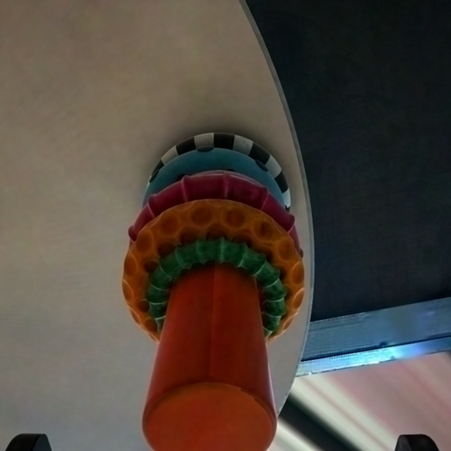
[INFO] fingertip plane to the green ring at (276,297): 0.06 m
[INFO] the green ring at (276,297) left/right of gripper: right
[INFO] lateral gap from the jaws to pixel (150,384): left by 0.02 m
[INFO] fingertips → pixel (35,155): 0.24 m
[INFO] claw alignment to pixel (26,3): left by 0.12 m / up by 0.12 m
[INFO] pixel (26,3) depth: 0.23 m
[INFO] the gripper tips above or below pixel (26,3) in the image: below
